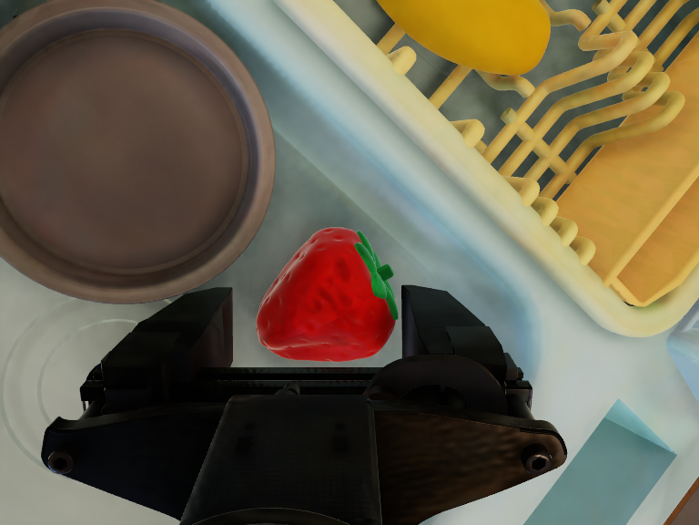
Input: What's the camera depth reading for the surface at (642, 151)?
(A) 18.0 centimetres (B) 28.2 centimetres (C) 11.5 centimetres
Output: A
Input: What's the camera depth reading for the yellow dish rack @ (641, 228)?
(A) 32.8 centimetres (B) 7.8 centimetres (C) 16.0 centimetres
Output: C
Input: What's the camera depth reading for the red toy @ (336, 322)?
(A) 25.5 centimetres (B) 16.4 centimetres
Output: B
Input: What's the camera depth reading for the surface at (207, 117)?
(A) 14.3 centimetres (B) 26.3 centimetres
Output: A
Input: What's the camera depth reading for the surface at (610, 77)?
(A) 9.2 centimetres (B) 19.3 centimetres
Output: B
